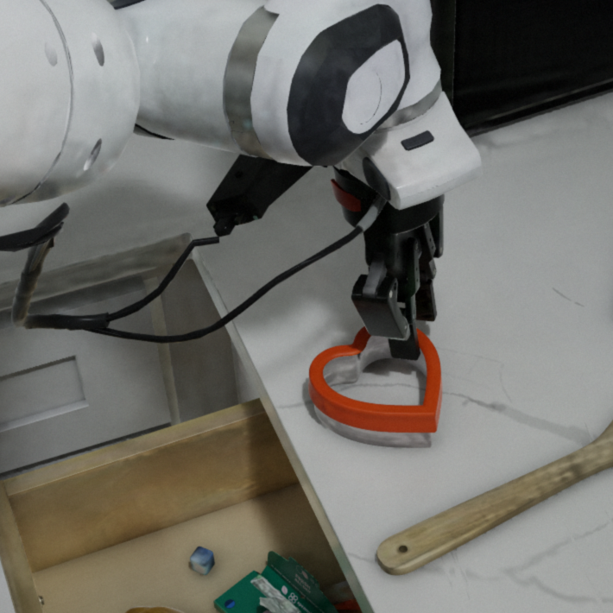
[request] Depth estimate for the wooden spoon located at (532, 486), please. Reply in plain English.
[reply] The distance from the camera to the wooden spoon located at (532, 486) is 104.7 cm.
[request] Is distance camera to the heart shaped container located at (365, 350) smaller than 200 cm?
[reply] yes
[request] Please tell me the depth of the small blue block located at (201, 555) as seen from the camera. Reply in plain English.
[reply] The z-distance from the camera to the small blue block located at (201, 555) is 124.4 cm.
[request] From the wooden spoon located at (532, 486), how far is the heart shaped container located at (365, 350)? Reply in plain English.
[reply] Going straight from the wooden spoon located at (532, 486) to the heart shaped container located at (365, 350) covers 17.4 cm.
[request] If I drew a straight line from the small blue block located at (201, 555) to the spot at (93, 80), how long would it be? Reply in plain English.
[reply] The spot at (93, 80) lies at a distance from the small blue block located at (201, 555) of about 65.2 cm.
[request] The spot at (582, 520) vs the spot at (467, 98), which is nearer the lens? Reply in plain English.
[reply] Between the spot at (467, 98) and the spot at (582, 520), the nearer to the camera turns out to be the spot at (582, 520).
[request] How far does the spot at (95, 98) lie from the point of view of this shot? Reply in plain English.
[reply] The distance between the camera and the spot at (95, 98) comes out to 67.4 cm.
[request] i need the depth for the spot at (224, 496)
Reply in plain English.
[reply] The estimated depth of the spot at (224, 496) from the camera is 129.2 cm.
